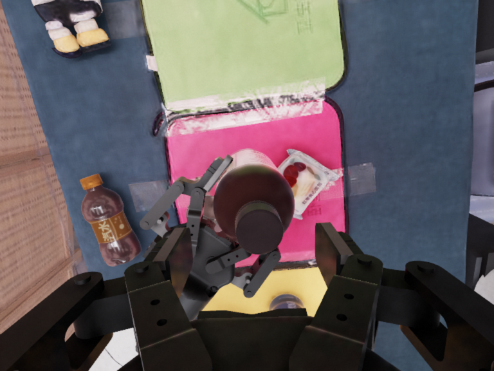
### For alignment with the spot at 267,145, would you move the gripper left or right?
Right.

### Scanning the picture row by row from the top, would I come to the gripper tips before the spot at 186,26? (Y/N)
N.

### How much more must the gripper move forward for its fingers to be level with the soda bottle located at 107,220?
303 mm.

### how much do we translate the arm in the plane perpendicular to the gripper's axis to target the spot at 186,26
101 mm left, then 191 mm up.

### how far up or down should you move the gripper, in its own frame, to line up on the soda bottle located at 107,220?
106 mm down.

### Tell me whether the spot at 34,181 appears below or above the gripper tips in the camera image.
Above.

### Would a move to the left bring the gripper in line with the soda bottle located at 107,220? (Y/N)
Y.

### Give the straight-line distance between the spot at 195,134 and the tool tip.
367 mm.

